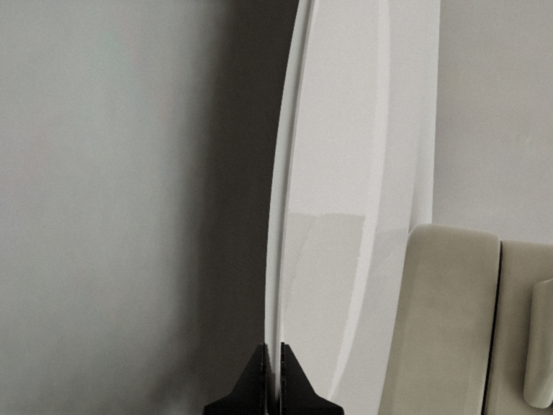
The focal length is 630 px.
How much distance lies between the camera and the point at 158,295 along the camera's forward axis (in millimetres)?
143

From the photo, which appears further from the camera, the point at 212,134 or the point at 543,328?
the point at 543,328

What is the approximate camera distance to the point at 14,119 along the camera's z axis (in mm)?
92

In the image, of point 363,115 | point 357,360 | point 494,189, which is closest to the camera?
point 363,115

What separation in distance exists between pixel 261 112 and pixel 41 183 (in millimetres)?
98

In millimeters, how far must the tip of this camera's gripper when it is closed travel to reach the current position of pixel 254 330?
40

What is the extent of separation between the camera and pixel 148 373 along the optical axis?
0.470 feet

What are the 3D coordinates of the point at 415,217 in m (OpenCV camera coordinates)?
(0.150, 0.011, 0.687)

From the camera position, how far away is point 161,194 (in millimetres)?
137

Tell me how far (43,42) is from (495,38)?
2.157 ft

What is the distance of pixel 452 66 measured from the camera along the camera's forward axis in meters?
0.722

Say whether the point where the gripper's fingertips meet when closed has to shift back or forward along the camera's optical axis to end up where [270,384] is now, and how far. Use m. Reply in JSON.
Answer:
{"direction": "back", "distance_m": 0.032}

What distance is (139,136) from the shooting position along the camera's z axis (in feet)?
0.412

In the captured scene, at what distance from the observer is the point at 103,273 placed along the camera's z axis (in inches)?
4.72

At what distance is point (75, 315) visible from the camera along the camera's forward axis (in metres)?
0.113

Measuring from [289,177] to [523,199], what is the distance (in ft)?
2.682

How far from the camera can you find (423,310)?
0.504 m

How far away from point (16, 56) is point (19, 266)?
3.2cm

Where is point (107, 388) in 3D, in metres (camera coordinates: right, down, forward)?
(-0.034, 0.036, 0.127)

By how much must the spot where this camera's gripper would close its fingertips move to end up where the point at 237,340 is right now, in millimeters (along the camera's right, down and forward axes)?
(-11, 4, 25)

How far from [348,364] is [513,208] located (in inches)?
25.11

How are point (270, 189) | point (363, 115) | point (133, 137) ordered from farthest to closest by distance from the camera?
point (363, 115) → point (270, 189) → point (133, 137)

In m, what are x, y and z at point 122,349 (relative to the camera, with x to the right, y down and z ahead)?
(-0.032, 0.029, 0.131)

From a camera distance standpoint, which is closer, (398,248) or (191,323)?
(191,323)

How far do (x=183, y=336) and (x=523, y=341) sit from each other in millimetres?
391

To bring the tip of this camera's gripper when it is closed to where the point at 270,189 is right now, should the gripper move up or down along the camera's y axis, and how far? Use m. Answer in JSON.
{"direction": "up", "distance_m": 0.043}

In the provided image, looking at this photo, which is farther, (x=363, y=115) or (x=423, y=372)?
(x=423, y=372)
